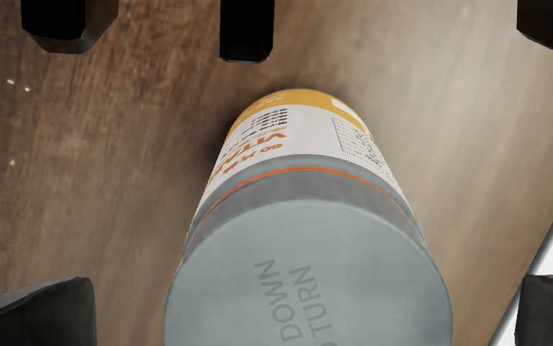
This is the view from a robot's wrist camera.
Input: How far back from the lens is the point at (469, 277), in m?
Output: 0.220 meters
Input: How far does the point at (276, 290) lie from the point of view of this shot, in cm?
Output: 10.2 centimeters
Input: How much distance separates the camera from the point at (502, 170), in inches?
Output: 8.2 inches
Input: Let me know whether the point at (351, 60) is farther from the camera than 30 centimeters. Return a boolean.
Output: false
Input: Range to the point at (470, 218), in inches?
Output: 8.4 inches
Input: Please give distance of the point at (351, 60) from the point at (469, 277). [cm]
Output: 9.2 centimeters
